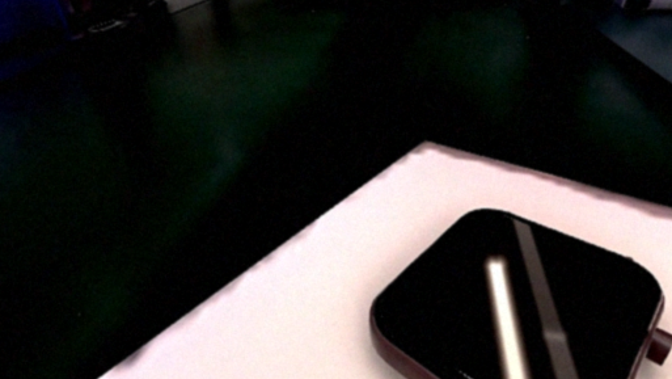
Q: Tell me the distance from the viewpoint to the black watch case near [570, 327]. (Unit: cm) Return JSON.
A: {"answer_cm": 6.7}
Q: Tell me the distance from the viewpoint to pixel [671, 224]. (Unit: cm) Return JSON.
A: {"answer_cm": 10.3}
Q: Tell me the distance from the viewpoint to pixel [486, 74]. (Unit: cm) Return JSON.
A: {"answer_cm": 20.6}
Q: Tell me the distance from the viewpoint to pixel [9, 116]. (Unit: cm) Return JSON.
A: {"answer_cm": 20.3}
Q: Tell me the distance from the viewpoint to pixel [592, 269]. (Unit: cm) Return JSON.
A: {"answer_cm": 7.7}
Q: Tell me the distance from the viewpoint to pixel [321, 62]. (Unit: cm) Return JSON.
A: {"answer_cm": 24.4}
